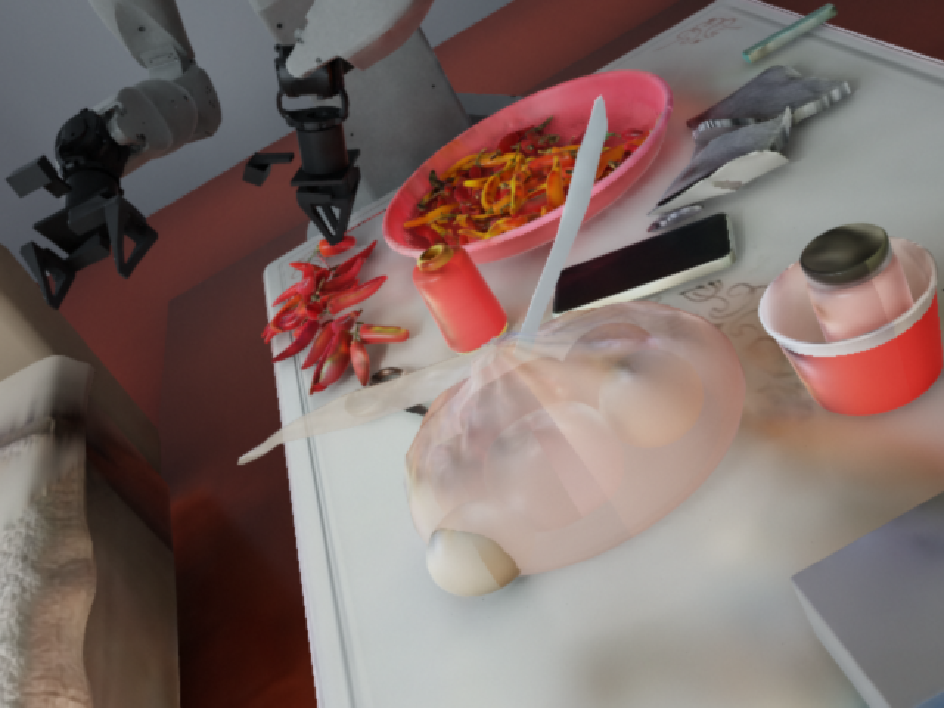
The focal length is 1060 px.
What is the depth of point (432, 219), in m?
1.22
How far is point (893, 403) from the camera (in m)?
0.69
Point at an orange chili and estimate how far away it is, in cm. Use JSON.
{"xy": [555, 196], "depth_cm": 108.6}
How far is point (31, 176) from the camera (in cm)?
110.7
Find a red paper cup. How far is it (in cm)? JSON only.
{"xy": [881, 365], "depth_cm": 66.4}
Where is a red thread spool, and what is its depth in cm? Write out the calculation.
Pixel: (457, 309)
Opposite edges: (429, 311), (485, 280)
Size in pixels = sqrt((485 - 429)^2 + (311 - 280)^2) = 64 px
Actual size ≈ 6.0 cm
Distance from the camera = focal length * actual size / size in pixels = 1060 * 6.0 / 64 = 99.4 cm
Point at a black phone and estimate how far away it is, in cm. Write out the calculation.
Pixel: (633, 282)
Opposite edges: (553, 299), (732, 237)
Size in pixels = sqrt((732 - 553)^2 + (299 - 237)^2) = 189 px
Actual size ≈ 17.3 cm
Distance from the camera = focal length * actual size / size in pixels = 1060 * 17.3 / 189 = 97.0 cm
